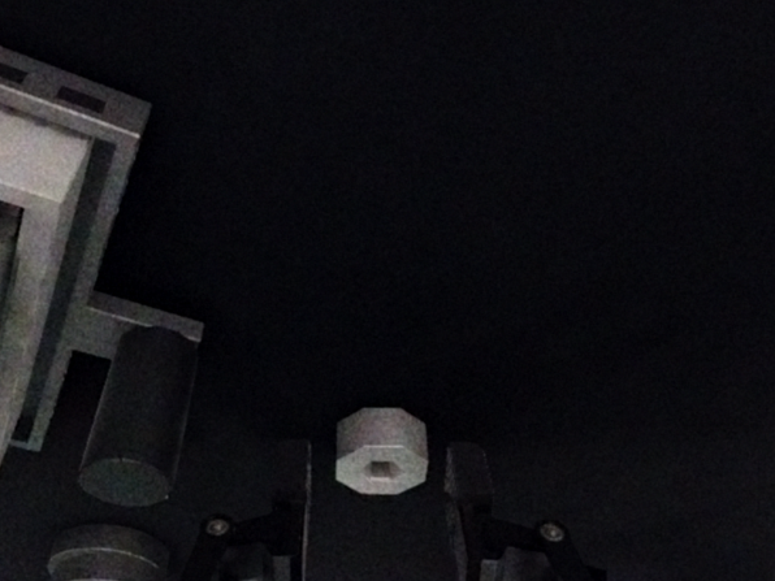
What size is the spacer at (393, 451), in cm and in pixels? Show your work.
Real size ≈ 2.2 cm
Endpoints: (336, 451), (427, 451)
Size in pixels = 427 - 336 = 91 px
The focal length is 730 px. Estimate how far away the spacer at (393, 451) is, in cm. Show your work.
Distance = focal length * real size / size in pixels = 730 * 2.2 / 91 = 17.6 cm
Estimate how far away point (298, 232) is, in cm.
14.0
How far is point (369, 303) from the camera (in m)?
0.154
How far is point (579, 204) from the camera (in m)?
0.135
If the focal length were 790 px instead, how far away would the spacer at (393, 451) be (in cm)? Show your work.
Distance = focal length * real size / size in pixels = 790 * 2.2 / 91 = 19.1 cm
